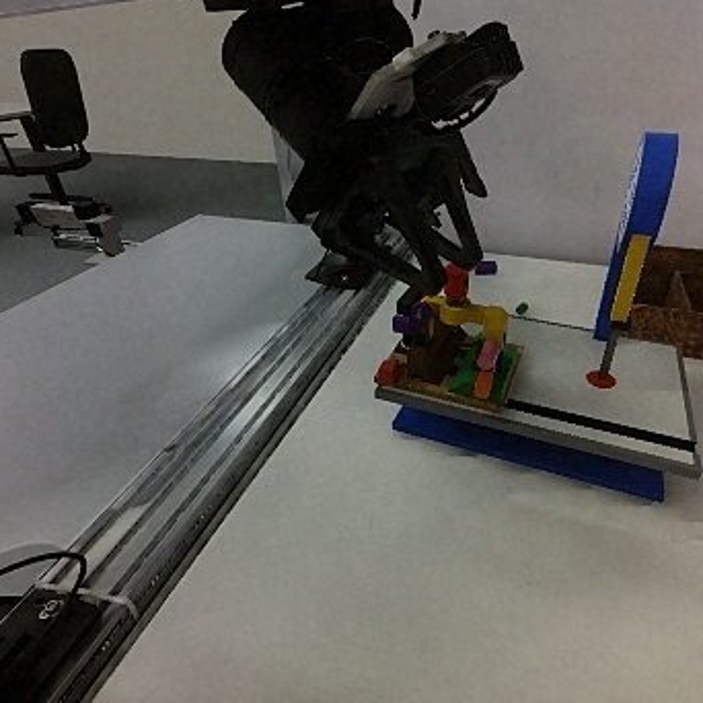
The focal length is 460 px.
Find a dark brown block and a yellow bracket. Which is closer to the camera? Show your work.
Dark brown block: at (447, 346), depth ≈ 56.8 cm
Yellow bracket: at (492, 331), depth ≈ 48.4 cm
Depths: 48.4 < 56.8
Answer: yellow bracket
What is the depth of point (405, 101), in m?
0.281
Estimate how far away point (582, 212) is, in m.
0.961
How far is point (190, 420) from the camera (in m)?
0.582
